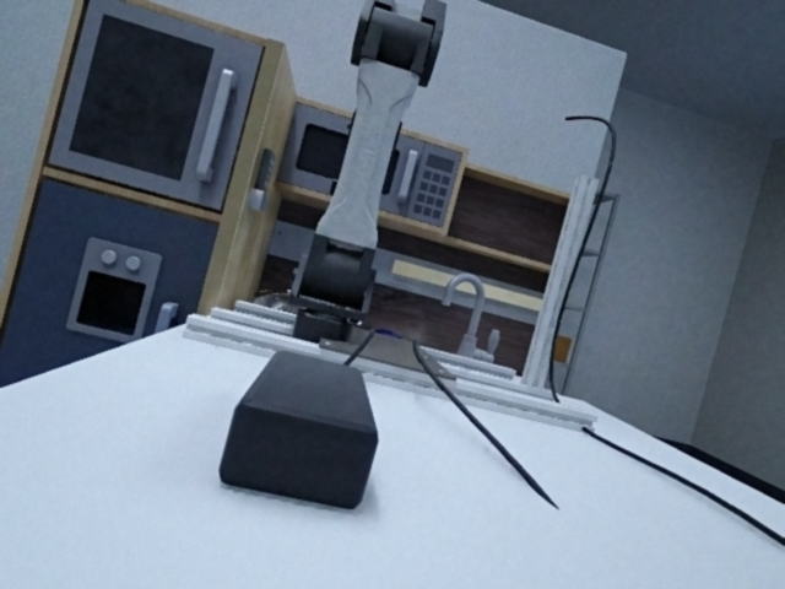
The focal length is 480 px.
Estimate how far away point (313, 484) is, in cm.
18.5
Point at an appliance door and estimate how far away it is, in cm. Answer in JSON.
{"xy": [144, 109], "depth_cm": 71.8}
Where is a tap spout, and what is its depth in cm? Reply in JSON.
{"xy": [476, 312], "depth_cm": 103.8}
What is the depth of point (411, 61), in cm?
52.1
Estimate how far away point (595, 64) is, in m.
1.28
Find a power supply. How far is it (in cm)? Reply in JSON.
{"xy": [317, 431], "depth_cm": 18.5}
